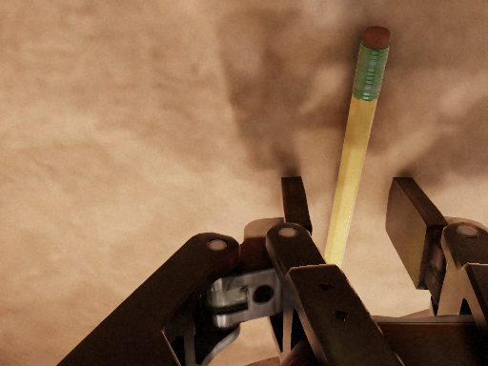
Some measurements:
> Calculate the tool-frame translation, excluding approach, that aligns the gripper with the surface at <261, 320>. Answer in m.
left by 0.027 metres, down by 0.073 metres
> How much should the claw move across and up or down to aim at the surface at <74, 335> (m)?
left by 0.117 metres, down by 0.086 metres
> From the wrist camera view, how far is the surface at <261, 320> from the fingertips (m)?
0.082 metres
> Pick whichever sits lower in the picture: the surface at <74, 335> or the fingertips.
the surface at <74, 335>
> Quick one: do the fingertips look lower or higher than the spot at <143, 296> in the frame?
higher
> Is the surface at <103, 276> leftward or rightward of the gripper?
left
